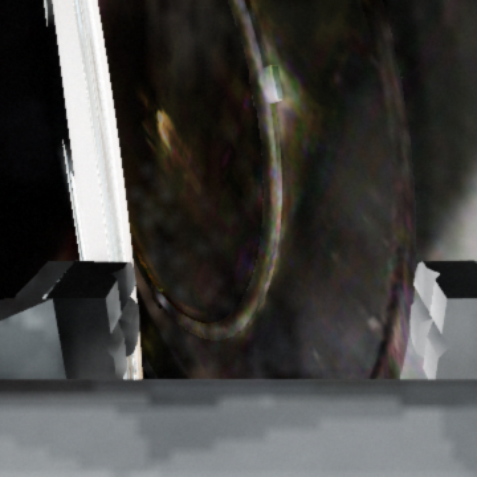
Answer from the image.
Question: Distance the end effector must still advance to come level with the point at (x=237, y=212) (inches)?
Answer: 6.5 inches

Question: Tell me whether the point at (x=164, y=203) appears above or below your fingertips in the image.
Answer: Above

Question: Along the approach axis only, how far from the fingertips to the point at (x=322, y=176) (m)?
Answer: 0.109 meters

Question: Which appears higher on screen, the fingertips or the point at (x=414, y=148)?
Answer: The point at (x=414, y=148)

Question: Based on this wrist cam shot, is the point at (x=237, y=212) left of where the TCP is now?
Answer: Yes

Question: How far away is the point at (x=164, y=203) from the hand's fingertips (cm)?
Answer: 26.2 centimeters

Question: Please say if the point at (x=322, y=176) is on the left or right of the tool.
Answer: Right

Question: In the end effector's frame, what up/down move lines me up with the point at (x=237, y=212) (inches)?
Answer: 1.6 inches down

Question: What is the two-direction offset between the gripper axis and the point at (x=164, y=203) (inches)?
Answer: 2.8 inches left and 2.5 inches down

